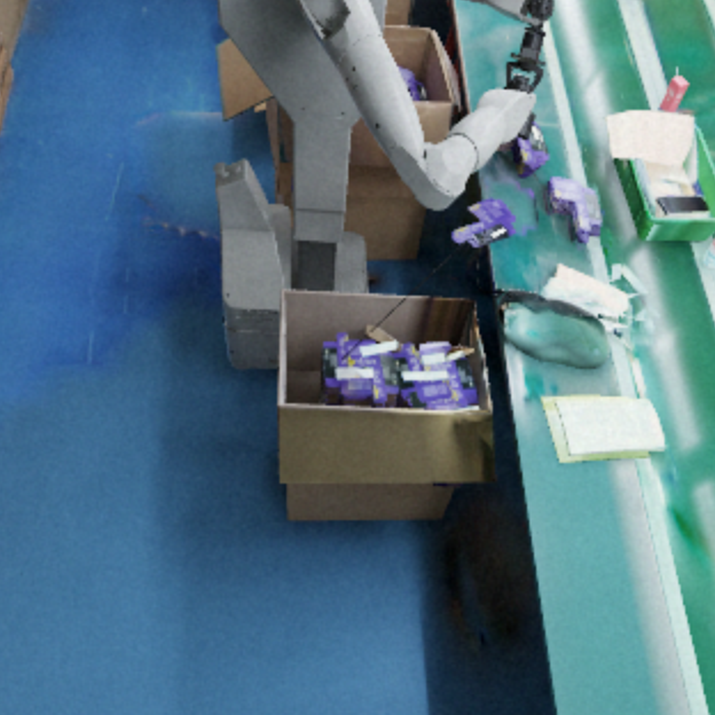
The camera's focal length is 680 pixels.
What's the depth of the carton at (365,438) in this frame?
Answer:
Approx. 5.8 ft.
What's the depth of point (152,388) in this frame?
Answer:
Approx. 8.4 ft.
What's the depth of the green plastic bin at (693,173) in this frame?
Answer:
Approx. 7.6 ft.
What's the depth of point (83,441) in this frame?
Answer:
Approx. 7.9 ft.
